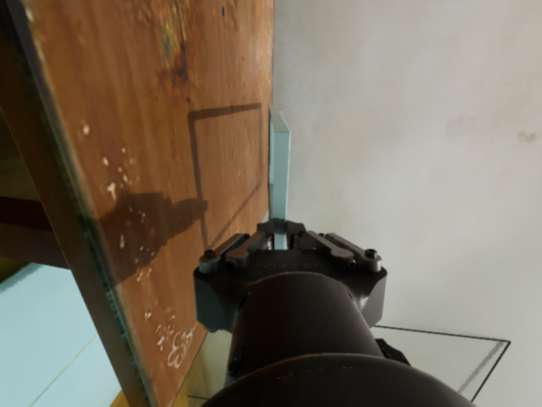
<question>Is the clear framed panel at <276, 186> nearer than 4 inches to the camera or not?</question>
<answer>No.</answer>
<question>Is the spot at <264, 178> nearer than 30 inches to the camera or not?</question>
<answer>Yes.</answer>
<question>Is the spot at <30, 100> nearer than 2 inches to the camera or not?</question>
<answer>No.</answer>
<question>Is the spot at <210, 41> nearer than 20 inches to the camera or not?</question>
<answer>Yes.</answer>
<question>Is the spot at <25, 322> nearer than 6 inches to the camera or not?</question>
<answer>No.</answer>
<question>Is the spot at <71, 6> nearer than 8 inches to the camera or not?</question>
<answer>Yes.</answer>
